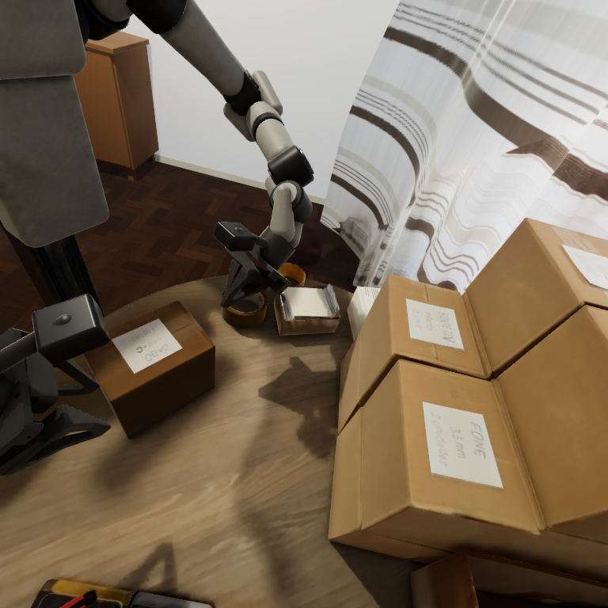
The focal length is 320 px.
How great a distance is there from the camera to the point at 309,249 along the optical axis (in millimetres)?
2178

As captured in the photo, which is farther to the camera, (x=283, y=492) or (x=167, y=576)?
(x=283, y=492)

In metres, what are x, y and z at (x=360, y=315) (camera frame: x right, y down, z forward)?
(0.121, 0.024, 0.682)

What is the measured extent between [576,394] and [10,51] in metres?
0.75

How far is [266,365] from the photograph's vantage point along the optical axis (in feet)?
2.03

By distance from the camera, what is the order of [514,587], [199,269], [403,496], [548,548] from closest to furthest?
[403,496], [548,548], [514,587], [199,269]

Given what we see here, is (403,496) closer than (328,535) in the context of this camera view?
Yes

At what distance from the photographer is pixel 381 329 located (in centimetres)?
43.3

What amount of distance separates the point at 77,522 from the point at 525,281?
619 mm

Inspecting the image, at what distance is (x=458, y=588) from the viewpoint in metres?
0.31

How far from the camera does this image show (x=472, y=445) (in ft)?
1.01

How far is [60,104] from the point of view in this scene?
51.7 cm

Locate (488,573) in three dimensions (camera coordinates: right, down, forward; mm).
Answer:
(204, 299, 355)

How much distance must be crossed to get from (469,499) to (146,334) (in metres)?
0.43

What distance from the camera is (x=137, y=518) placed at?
42.2 centimetres

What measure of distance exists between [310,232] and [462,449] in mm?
2128

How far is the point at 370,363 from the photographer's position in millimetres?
444
